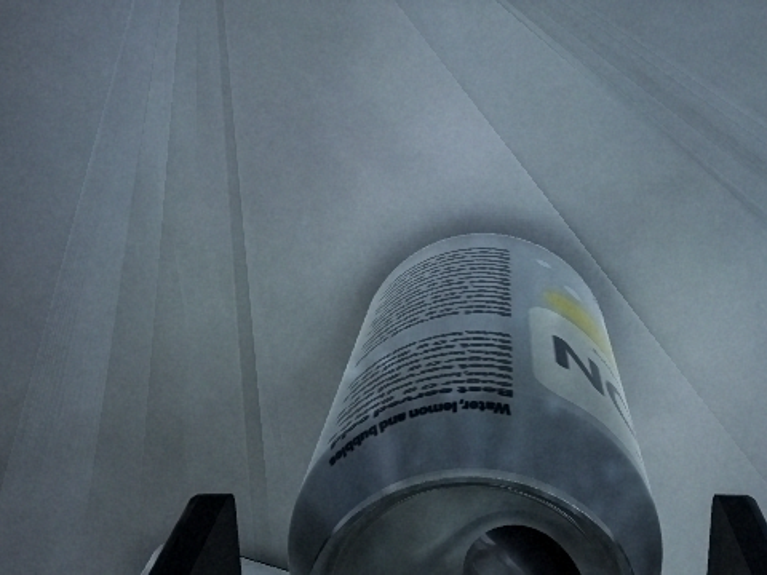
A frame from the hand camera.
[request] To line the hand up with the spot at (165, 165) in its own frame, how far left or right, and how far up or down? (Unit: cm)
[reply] 8.2 centimetres to the left, 4.7 centimetres up
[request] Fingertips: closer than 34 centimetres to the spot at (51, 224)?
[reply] yes
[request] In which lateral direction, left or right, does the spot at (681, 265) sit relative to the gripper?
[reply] right
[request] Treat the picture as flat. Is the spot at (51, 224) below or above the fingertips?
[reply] above
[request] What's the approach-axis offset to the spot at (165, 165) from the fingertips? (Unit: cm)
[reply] around 8.8 centimetres
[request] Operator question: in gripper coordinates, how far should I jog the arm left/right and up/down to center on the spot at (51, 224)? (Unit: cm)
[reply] 11.5 centimetres to the left, 3.1 centimetres up
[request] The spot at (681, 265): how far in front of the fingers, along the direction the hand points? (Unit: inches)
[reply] around 3.4 inches
